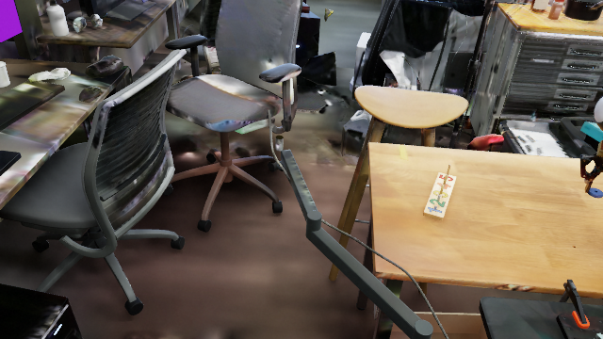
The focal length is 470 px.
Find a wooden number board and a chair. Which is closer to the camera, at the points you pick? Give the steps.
Wooden number board: at (443, 195), depth ≈ 135.0 cm
Chair: at (259, 81), depth ≈ 247.4 cm
Comparison: 135.0 < 247.4
Answer: wooden number board
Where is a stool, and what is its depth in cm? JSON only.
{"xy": [382, 107], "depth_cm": 175.0}
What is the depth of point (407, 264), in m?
1.137
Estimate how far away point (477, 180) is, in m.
1.440
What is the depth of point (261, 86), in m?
2.487
